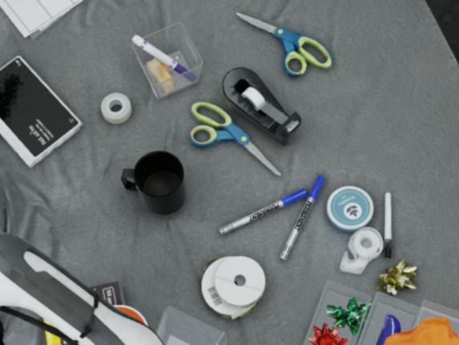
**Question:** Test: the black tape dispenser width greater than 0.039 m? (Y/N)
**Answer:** Y

